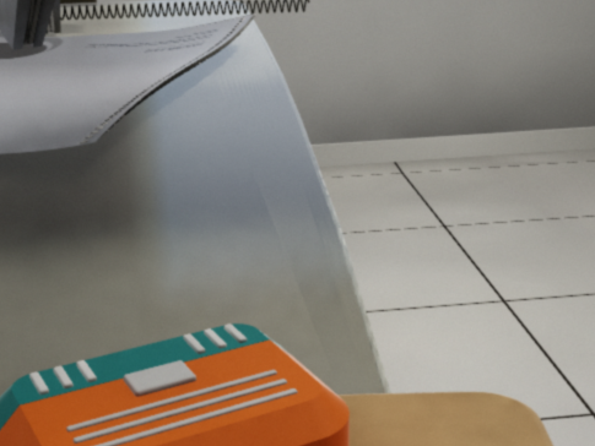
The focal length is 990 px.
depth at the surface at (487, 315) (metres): 1.98
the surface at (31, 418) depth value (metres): 0.17
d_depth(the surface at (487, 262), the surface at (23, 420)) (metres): 2.07
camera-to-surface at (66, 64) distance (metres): 0.61
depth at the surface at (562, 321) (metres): 1.95
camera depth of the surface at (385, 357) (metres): 1.83
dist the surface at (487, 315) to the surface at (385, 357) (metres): 0.28
